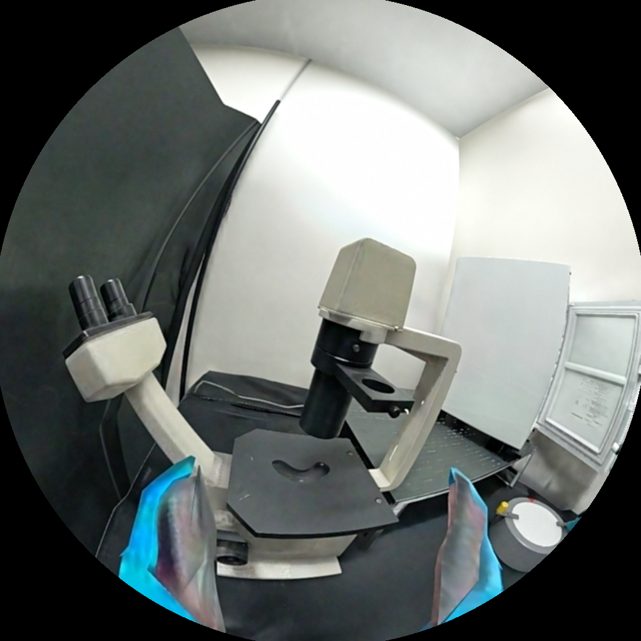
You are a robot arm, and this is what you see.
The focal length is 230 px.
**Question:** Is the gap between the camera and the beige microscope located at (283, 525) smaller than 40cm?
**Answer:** yes

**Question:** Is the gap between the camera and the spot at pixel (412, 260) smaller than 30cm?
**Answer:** yes

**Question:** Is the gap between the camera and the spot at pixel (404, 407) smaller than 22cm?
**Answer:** yes

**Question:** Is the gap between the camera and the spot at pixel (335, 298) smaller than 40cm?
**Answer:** yes

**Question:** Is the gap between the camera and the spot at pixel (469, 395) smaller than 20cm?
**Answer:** no

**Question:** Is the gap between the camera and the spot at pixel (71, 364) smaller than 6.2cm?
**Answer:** no

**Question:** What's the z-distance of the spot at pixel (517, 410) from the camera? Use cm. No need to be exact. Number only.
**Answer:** 34

